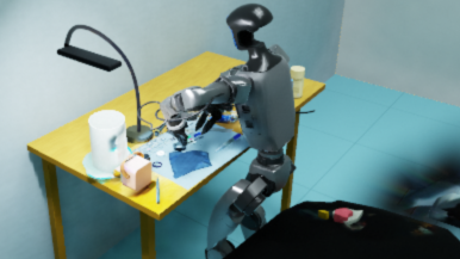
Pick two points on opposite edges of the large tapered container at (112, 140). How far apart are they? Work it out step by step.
Physical size: about 11.5 cm
Endpoints: (90, 142), (126, 139)
Apparent size = sqrt((126 - 90)^2 + (142 - 139)^2) = 36 px
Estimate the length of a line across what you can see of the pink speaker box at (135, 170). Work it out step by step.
Physical size: about 13.0 cm
Endpoints: (135, 151), (135, 190)
Apparent size = 190 - 151 = 39 px
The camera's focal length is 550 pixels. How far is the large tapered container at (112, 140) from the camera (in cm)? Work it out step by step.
Depth = focal length * physical size / apparent size = 550 * 11.5 / 36 = 175.7 cm
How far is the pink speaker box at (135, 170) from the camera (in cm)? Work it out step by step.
Depth = focal length * physical size / apparent size = 550 * 13.0 / 39 = 183.3 cm
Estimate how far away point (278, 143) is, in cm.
180.3
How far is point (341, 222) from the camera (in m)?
2.039
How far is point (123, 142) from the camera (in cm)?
179.8
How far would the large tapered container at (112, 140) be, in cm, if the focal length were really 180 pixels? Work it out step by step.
Depth = focal length * physical size / apparent size = 180 * 11.5 / 36 = 57.5 cm
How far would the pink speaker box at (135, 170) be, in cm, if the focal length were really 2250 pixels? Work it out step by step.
Depth = focal length * physical size / apparent size = 2250 * 13.0 / 39 = 750.0 cm
